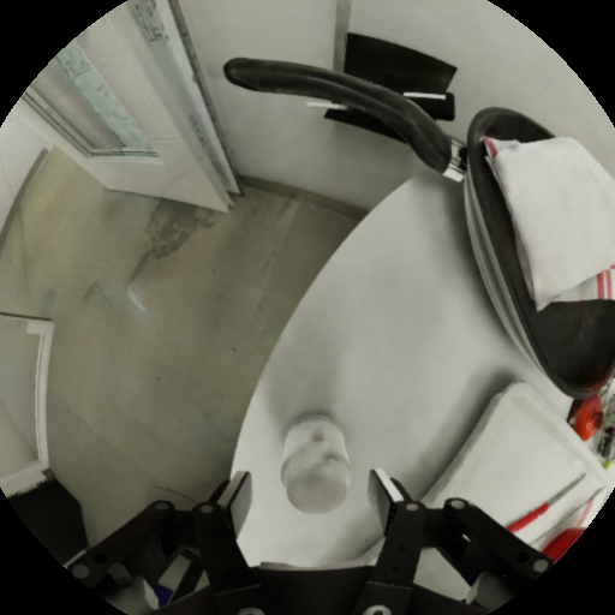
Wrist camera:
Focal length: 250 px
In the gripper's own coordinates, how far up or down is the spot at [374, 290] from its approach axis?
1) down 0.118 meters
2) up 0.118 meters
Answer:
2) up 0.118 meters
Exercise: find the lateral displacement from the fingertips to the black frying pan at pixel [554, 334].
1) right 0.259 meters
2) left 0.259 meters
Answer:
1) right 0.259 meters
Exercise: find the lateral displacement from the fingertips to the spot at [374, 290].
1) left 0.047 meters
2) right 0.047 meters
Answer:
2) right 0.047 meters
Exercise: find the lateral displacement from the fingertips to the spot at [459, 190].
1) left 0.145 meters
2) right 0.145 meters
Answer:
2) right 0.145 meters
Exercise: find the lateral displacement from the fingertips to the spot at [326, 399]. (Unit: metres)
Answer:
Right 0.012 meters
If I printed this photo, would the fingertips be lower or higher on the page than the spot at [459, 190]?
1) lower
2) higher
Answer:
1) lower
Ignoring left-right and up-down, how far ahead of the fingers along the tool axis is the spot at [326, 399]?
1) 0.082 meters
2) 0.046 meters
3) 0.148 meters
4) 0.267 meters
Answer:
2) 0.046 meters
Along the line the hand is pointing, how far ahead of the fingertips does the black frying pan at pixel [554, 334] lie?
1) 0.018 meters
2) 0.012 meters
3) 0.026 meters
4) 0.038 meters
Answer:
4) 0.038 meters
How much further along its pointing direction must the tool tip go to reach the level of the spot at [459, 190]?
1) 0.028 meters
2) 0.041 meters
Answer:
2) 0.041 meters
